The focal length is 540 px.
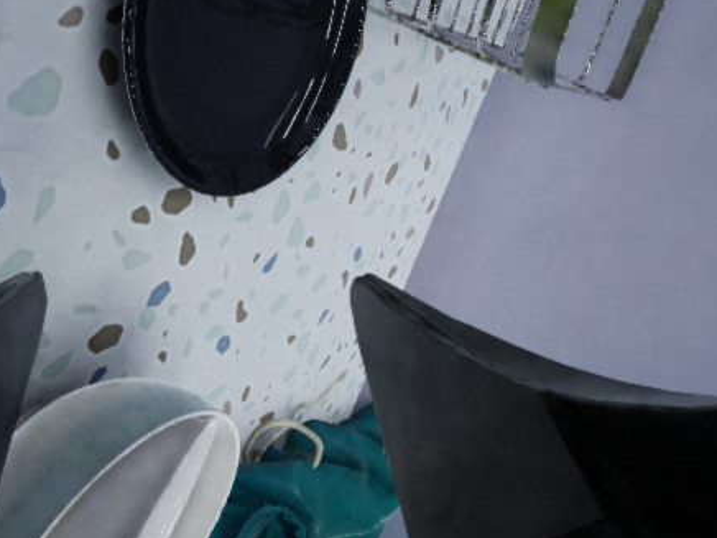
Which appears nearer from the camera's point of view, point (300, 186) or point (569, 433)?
point (569, 433)

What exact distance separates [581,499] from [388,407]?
0.208 feet

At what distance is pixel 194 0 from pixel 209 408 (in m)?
0.16

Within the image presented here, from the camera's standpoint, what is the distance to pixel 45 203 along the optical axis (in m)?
0.18

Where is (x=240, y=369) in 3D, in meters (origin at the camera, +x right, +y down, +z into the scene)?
(-0.080, 0.066, 0.362)

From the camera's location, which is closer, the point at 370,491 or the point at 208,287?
the point at 208,287

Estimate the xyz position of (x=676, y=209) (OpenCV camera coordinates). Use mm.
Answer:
(269, -57, 532)

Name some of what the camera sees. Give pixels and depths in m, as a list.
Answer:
- black plate (260, 73): 0.243 m
- dish rack (553, 13): 0.230 m
- pale blue-grey bowl (60, 469): 0.166 m

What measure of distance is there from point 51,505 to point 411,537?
11.0 cm

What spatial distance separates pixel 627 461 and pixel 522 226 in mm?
531

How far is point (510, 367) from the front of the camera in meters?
0.09

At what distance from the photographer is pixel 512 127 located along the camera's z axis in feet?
1.90

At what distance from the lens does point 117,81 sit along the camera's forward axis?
181 millimetres

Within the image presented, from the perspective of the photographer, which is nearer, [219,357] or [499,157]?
[219,357]

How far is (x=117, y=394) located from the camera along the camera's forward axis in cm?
19.5

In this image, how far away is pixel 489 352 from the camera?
101 millimetres

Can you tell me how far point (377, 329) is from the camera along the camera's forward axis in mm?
139

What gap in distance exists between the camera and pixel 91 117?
0.18 metres
